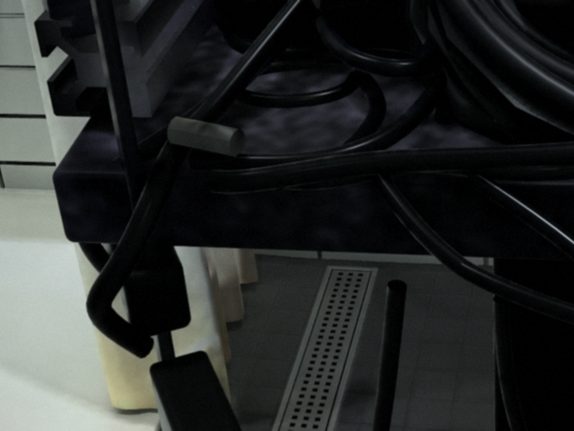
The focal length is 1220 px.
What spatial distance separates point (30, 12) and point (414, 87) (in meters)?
0.860

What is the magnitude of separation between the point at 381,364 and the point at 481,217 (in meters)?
0.070

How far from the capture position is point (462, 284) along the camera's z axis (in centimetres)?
161.3

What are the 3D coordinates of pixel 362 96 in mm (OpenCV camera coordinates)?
(23, -36, 370)

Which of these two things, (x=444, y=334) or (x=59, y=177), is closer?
(x=59, y=177)

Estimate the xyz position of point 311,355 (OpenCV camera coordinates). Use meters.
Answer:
(0.030, 0.174, 1.517)

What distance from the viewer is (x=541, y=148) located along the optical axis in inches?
12.27

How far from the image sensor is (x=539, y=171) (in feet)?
1.024

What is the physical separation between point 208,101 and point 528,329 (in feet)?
1.228

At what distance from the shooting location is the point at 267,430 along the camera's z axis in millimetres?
1411

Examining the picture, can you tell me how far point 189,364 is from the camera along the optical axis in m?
0.337

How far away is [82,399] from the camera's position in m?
1.474

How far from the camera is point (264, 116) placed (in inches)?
14.38

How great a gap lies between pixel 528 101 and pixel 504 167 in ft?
0.082

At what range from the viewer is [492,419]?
139.1cm

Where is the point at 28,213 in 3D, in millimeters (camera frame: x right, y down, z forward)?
(-371, -3, 1754)

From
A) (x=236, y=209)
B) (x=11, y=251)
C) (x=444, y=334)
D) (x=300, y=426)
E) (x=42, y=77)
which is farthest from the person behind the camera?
(x=11, y=251)

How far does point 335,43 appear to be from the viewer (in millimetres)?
360

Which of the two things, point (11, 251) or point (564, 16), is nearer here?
point (564, 16)

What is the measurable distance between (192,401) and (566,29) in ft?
0.475

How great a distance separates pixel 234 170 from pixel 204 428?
0.068 metres

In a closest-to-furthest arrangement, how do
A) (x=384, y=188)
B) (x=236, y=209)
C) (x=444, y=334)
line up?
1. (x=384, y=188)
2. (x=236, y=209)
3. (x=444, y=334)

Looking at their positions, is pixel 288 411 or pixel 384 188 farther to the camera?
pixel 288 411
